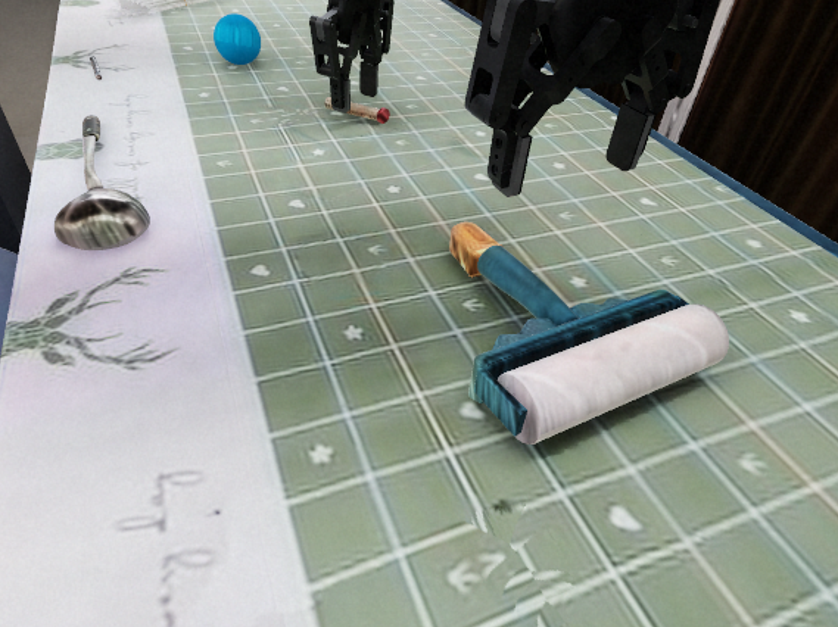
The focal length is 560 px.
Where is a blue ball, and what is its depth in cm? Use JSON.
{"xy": [237, 43], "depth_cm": 76.3}
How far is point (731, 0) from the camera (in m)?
0.94
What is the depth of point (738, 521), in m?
0.32
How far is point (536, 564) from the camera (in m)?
0.29
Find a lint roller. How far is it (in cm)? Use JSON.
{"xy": [530, 380], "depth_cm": 32.1}
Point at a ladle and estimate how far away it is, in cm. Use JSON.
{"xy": [96, 222], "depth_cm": 45.6}
